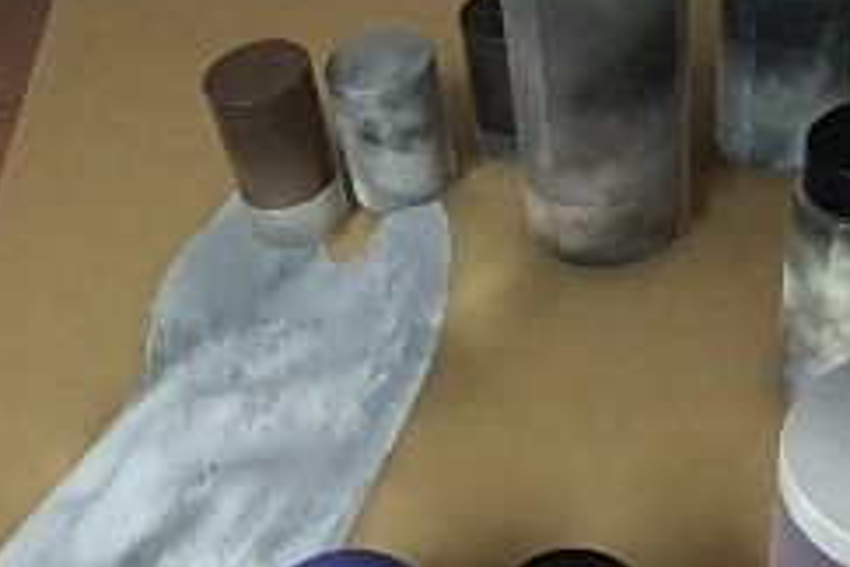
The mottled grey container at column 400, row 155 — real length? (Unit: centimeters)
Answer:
9.8 centimeters
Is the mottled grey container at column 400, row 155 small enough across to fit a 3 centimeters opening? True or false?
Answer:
false
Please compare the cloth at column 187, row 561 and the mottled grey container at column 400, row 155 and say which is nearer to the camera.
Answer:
the cloth
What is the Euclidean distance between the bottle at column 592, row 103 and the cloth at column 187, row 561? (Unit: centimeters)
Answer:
27.9 centimeters
